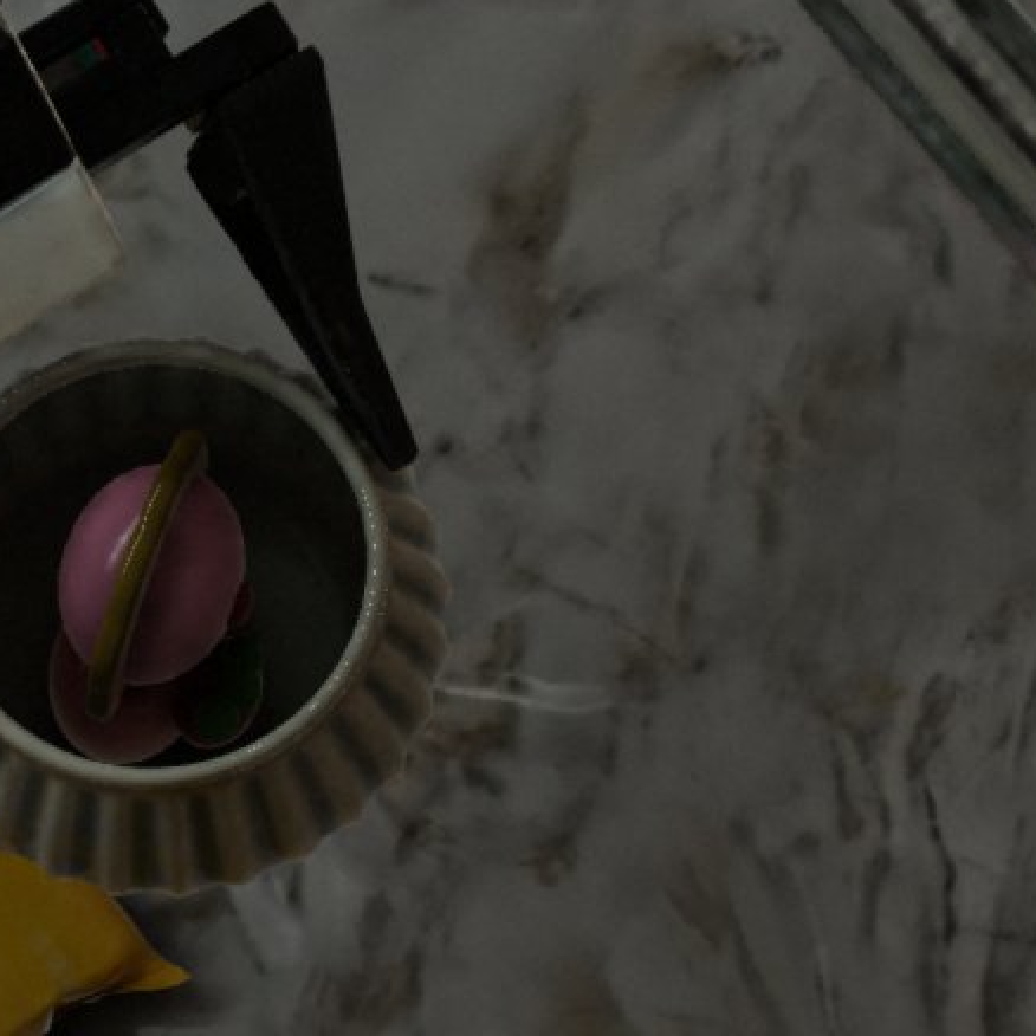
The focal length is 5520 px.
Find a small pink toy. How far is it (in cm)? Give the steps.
Position in the image: (124, 559)
Edge pixels: (61, 614), (248, 580)
Span in pixels = sqrt((248 - 61)^2 + (614 - 580)^2) = 190 px
Real span ≈ 3.5 cm
Depth = focal length * real span / span in pixels = 5520 * 3.5 / 190 = 101.7 cm
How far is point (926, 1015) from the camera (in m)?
1.32
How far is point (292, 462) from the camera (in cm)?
106.7
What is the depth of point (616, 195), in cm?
137.1
